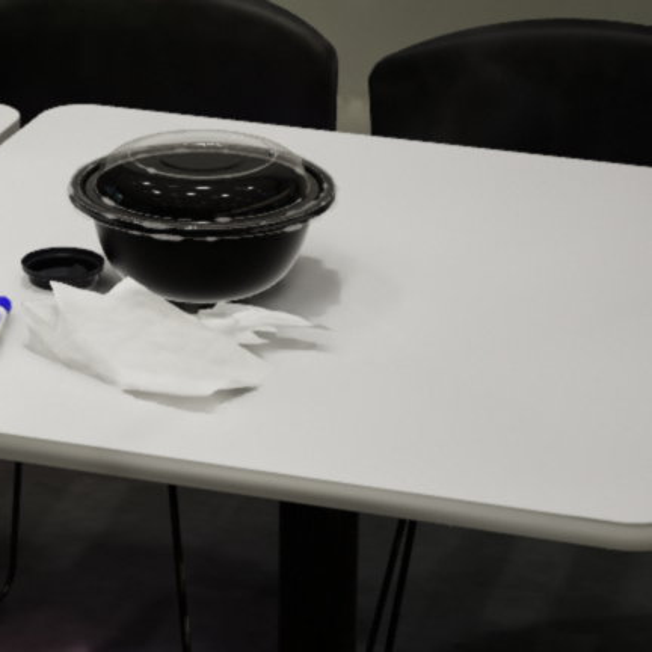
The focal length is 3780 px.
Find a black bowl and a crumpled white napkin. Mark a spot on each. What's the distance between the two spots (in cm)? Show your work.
Black bowl: pixel (243, 233), depth: about 354.6 cm
Crumpled white napkin: pixel (88, 323), depth: about 349.5 cm
Gap across the image: about 16.9 cm
Depth gap = 354.6 - 349.5 = 5.1 cm
Straight-line distance = sqrt(gap across the image^2 + depth gap^2) = sqrt(16.9^2 + 5.1^2) = 17.7 cm
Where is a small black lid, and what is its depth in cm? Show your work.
Location: (82, 261)
Edge pixels: (23, 269), (102, 269)
Apparent size = 102 - 23 = 79 px
Actual size: about 7.7 cm
Depth = focal length * actual size / apparent size = 3780 * 7.7 / 79 = 368.4 cm
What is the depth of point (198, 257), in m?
3.576
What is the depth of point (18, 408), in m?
3.391
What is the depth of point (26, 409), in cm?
338.7
